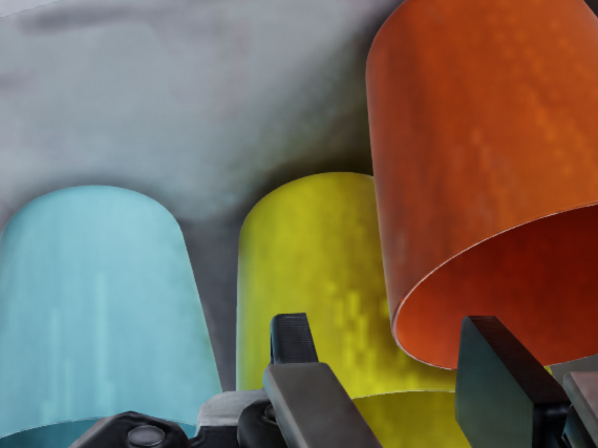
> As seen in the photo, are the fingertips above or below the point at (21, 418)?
Above
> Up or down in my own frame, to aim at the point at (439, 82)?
up
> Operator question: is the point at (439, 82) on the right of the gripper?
Yes
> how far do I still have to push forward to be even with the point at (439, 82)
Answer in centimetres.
4.5
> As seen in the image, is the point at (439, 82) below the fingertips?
No
